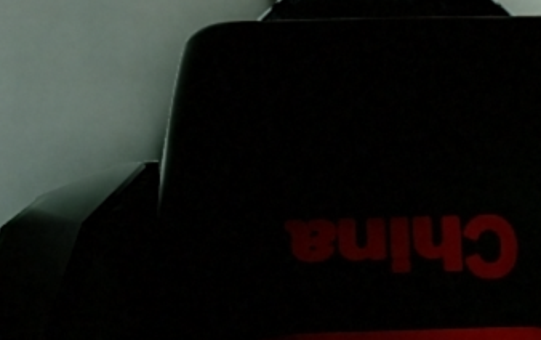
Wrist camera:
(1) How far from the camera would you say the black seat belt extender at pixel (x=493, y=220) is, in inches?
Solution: About 3 inches.
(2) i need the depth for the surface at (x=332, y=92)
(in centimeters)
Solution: About 9 centimeters.
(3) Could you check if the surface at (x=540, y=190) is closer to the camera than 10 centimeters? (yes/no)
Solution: Yes.
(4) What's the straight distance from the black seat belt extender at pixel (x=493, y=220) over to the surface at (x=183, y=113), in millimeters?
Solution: I get 32 millimeters.
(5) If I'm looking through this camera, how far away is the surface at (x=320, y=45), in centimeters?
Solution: Roughly 9 centimeters.
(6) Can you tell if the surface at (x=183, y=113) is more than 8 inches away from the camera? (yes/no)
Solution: No.
